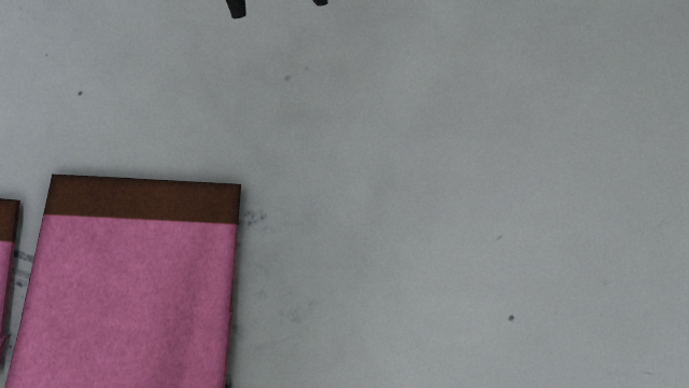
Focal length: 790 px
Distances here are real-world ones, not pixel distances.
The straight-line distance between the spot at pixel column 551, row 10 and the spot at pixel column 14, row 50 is 33 centimetres.
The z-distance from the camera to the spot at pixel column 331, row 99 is 48 centimetres.
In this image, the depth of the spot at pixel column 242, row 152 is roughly 46 centimetres.
